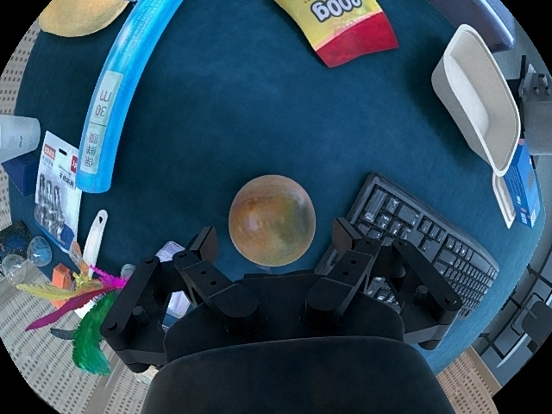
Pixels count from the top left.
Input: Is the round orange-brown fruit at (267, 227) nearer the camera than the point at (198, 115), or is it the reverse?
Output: round orange-brown fruit at (267, 227)
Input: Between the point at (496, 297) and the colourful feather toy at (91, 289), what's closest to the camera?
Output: colourful feather toy at (91, 289)
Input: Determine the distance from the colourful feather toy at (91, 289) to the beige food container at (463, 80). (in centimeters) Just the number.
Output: 54.3
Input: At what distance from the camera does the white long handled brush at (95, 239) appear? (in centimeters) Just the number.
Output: 19.8
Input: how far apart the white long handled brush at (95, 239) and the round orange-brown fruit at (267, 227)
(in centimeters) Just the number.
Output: 23.4
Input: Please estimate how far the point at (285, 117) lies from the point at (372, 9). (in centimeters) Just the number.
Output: 16.0
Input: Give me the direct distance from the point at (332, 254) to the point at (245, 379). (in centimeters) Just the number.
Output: 20.0
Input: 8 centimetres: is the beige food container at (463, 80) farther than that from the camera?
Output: yes
